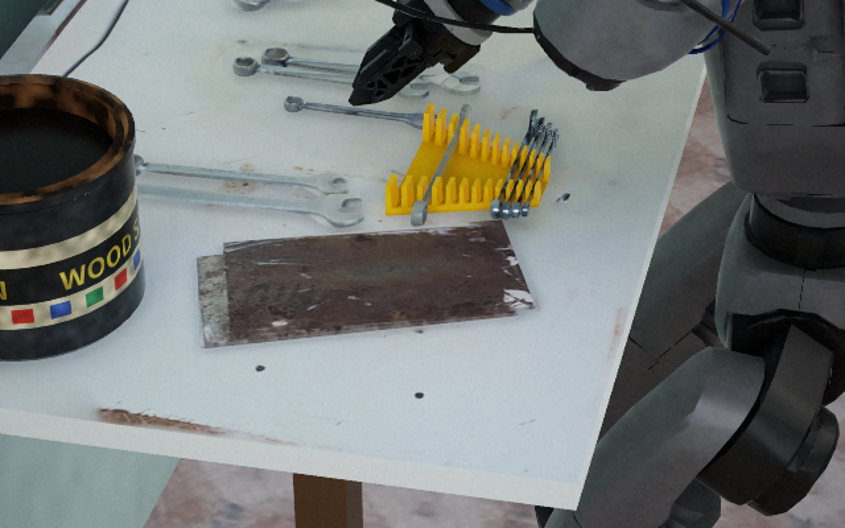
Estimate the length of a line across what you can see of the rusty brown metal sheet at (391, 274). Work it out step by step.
Real span ≈ 19.4 cm
Edge pixels: (223, 289), (518, 263)
Span in pixels = sqrt((518 - 223)^2 + (289 - 263)^2) = 296 px
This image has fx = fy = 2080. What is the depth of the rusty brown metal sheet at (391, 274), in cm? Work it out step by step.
Distance from the camera = focal length * real span / span in pixels = 2080 * 19.4 / 296 = 136.3 cm
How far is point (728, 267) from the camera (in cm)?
148.0
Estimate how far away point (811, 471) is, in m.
1.422
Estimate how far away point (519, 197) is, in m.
1.420
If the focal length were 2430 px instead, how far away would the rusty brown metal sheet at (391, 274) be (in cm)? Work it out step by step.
Distance from the camera = focal length * real span / span in pixels = 2430 * 19.4 / 296 = 159.3 cm
